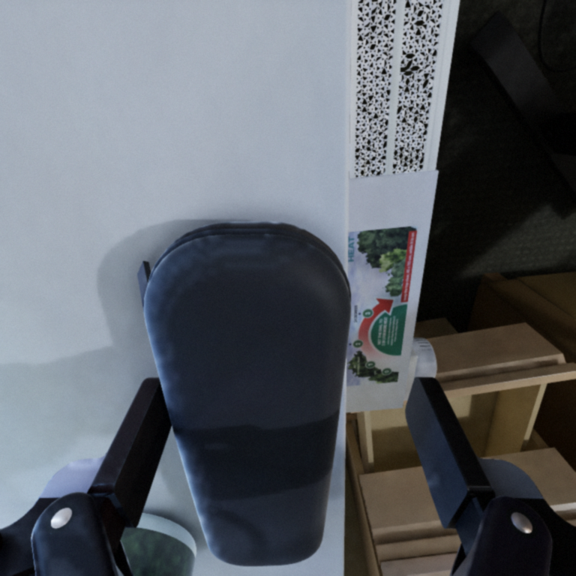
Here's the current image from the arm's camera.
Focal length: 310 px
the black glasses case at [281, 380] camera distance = 0.090 m
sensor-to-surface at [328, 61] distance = 0.084 m
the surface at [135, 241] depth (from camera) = 0.108 m
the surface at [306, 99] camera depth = 0.088 m
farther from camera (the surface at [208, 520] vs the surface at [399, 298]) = the surface at [399, 298]
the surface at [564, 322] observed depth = 0.747 m
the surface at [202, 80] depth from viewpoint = 0.085 m
